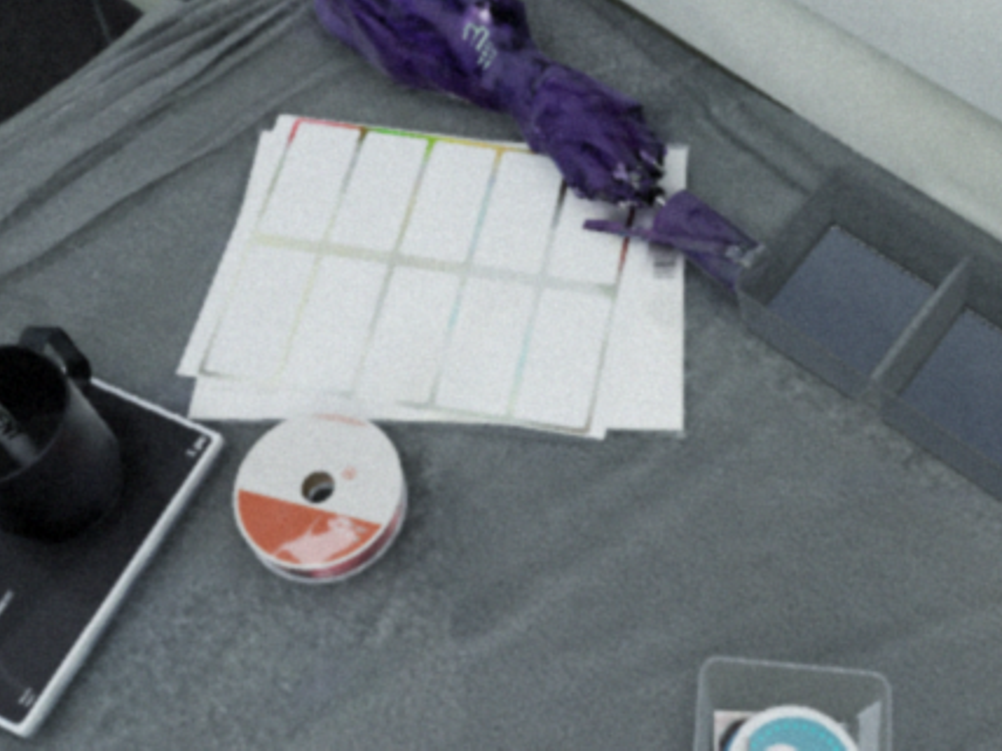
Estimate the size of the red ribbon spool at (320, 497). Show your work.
Physical size ≈ 9.7 cm
Edge pixels: (243, 536), (397, 459)
Size in the image = √((397 - 243)² + (536 - 459)²) = 172 px
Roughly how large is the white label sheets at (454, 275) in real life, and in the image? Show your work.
Physical size ≈ 28.2 cm
Edge pixels: (229, 241), (636, 303)
Size in the image = √((636 - 229)² + (303 - 241)²) = 412 px
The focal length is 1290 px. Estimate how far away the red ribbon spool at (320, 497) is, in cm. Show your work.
Distance from the camera = focal length × physical size / size in the image = 1290 × 9.7 / 172 = 72.7 cm
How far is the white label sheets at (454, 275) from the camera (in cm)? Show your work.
Distance from the camera = focal length × physical size / size in the image = 1290 × 28.2 / 412 = 88.3 cm
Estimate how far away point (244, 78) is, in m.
0.96
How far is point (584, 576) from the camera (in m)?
0.77
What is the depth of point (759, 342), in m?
0.86
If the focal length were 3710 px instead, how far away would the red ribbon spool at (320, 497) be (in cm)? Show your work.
Distance from the camera = focal length × physical size / size in the image = 3710 × 9.7 / 172 = 209.2 cm
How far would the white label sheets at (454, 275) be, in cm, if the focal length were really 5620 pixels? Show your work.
Distance from the camera = focal length × physical size / size in the image = 5620 × 28.2 / 412 = 384.7 cm
